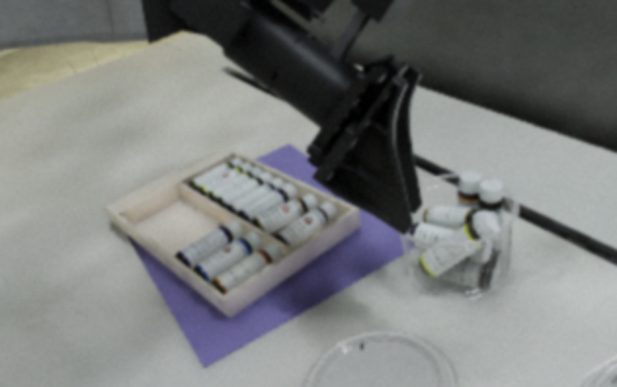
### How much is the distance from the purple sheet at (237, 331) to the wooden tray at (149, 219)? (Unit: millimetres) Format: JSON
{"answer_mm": 265}

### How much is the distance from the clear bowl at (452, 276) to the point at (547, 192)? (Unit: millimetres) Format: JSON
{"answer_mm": 202}

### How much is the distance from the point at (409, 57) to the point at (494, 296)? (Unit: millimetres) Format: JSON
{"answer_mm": 578}

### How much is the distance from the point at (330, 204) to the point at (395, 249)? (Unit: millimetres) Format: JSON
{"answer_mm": 97}

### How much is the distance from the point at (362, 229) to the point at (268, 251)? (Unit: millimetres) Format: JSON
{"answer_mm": 110}

